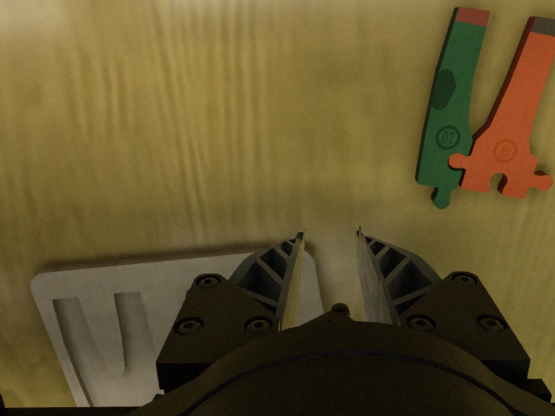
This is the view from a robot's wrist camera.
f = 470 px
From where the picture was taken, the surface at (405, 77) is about 18.9 centimeters away.
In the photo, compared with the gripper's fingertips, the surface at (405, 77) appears higher.
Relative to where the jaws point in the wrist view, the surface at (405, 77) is 4.9 centimeters up.
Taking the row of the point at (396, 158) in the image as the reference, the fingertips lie below it.
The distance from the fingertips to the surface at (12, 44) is 14.4 centimeters.
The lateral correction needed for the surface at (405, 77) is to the right.
